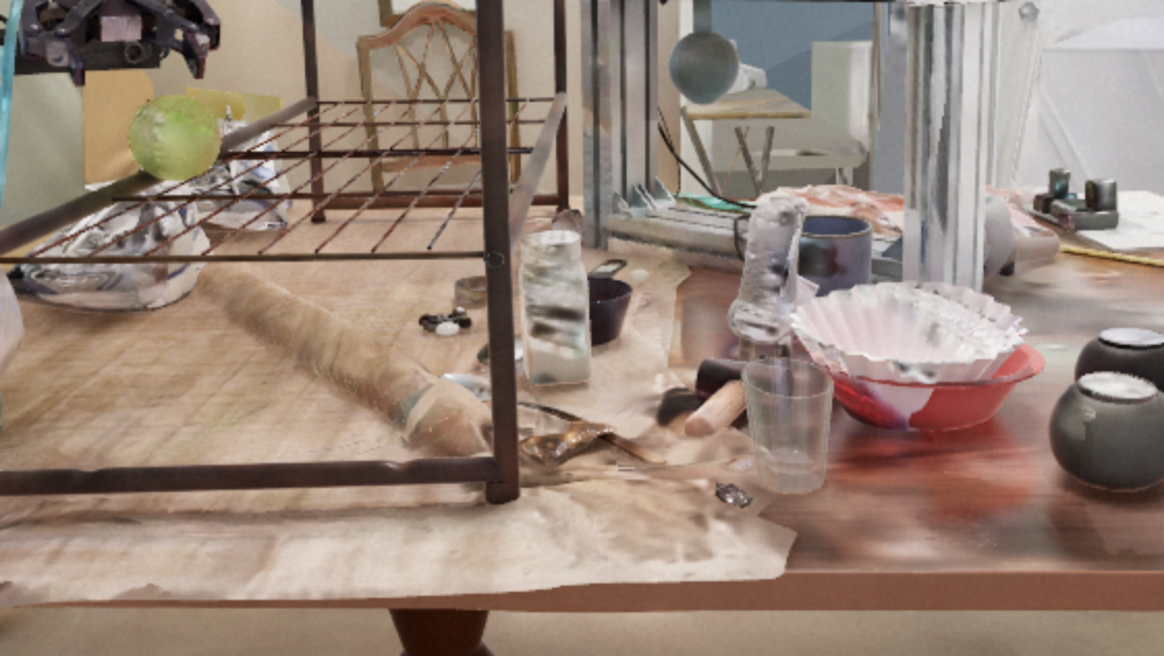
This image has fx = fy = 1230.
### How far away from the viewer does the white paper filters sit? Tell me briefly.
The depth of the white paper filters is 33.9 in.

### Grasp planning: width of the jar? Tell me briefly.
Width-wise, the jar comes in at 1.9 in.

### The yellow-green tennis ball or the candle holder @ 1146,441, farther from camera? Use a full sentence.
In terms of distance to the camera, between the yellow-green tennis ball and the candle holder @ 1146,441 the larger belongs to the yellow-green tennis ball.

### Along its longest axis, how long is the jar? Use a full sentence.
From one end to the other, the jar is roughly 4.2 in.

### What's the range from the camera to the jar? Use a full sentence.
The jar has a depth from the camera of 33.8 in.

